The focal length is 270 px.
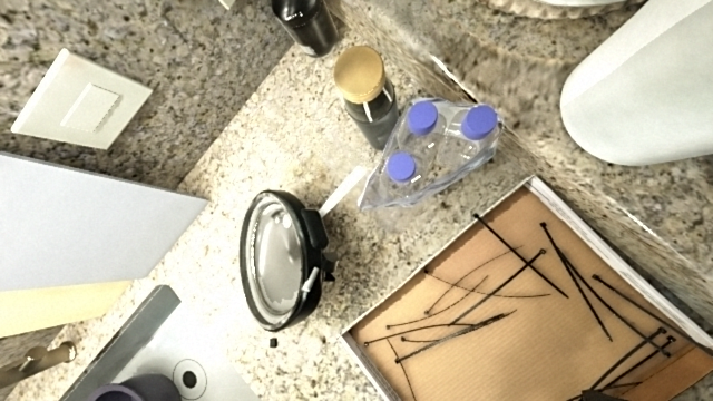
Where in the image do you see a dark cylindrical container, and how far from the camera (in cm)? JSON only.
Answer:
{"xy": [318, 35], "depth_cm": 45.3}

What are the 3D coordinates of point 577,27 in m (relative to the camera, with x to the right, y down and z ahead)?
(0.267, -0.209, 0.323)

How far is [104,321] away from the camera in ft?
1.996

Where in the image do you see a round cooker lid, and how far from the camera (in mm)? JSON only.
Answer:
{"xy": [269, 275], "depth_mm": 486}

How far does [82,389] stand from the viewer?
2.249 ft

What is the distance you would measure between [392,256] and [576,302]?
289mm

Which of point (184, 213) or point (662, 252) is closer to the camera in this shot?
point (662, 252)

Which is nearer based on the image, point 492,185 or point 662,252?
point 662,252

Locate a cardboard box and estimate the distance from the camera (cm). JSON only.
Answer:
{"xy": [535, 341], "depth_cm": 42.4}

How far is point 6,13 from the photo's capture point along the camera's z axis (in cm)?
24.8

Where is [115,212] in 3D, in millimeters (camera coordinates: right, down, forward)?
(-387, 19, 430)

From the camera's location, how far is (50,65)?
29.5 centimetres

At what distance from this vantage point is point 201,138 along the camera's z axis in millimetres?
528

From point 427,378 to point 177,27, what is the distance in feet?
2.142

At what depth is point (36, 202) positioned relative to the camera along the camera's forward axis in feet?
1.135

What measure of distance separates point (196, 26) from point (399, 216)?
418mm

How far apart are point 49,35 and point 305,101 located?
0.328 meters

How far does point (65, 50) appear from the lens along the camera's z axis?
0.954 feet

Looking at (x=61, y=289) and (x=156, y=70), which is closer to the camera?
(x=156, y=70)

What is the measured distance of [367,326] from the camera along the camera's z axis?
481 mm
